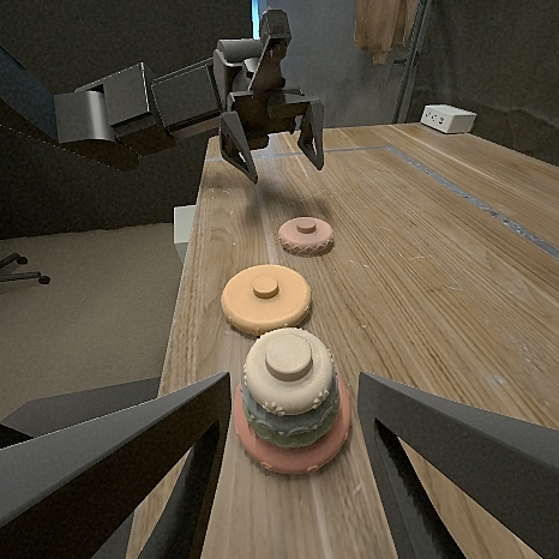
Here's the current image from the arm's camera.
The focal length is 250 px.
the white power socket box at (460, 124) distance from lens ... 27.6 inches.
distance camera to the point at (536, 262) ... 11.9 inches.
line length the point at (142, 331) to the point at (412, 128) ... 57.0 inches.
